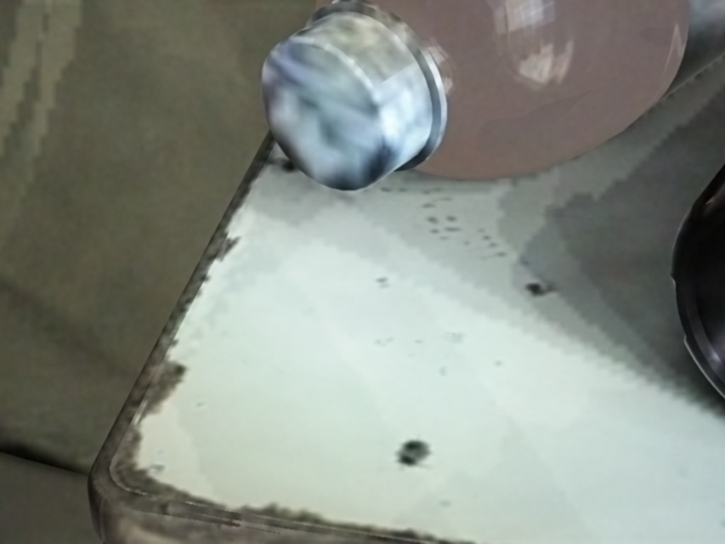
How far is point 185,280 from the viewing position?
0.744 m

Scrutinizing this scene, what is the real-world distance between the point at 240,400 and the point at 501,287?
0.053 m

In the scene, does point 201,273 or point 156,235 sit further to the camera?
point 156,235

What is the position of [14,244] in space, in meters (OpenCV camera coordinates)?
(-0.114, -0.009, 0.755)

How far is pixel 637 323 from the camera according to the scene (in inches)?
14.90

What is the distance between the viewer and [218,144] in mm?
760

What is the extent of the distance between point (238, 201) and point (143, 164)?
0.352 metres

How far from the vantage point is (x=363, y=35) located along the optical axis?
37.3cm

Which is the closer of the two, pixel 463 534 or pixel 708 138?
pixel 463 534

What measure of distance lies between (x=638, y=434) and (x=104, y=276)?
413mm

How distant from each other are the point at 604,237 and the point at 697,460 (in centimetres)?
6.3

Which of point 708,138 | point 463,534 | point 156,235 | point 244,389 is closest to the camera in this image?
point 463,534

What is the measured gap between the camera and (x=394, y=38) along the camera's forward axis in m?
0.374

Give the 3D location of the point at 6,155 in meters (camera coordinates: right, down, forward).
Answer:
(-0.119, -0.039, 0.769)

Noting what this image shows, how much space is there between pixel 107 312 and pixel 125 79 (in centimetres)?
8.2

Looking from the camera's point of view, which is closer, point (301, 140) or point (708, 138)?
point (301, 140)

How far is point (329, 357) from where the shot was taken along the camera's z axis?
0.371 meters

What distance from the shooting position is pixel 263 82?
1.256 ft

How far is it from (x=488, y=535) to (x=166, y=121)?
446mm

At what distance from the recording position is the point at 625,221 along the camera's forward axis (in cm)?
40.5

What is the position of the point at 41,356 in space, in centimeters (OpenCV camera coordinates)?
(-10.3, 2.7, 73.8)

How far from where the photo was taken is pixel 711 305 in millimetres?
346

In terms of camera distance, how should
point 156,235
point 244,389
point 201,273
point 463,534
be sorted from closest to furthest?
1. point 463,534
2. point 244,389
3. point 201,273
4. point 156,235
